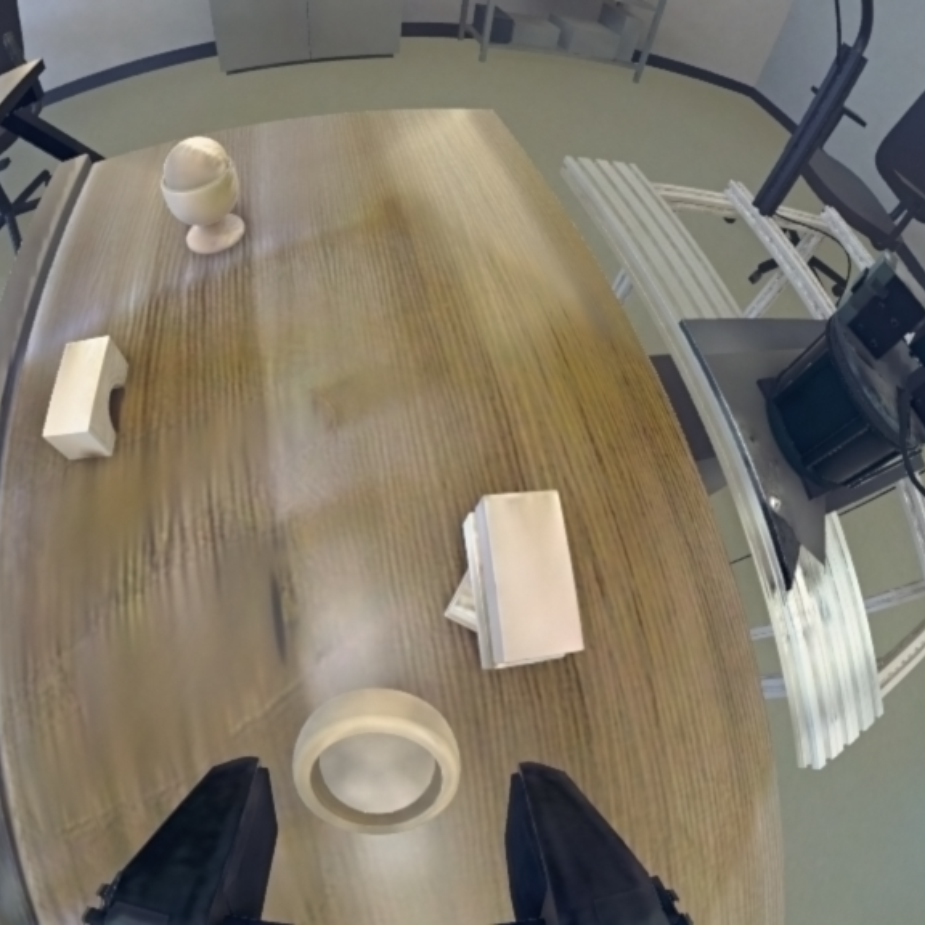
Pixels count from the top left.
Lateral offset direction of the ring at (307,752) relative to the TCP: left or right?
left

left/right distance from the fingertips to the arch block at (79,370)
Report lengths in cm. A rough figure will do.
left 17

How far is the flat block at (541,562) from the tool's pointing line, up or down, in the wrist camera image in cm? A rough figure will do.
up 4

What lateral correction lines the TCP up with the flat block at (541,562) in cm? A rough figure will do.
right 5

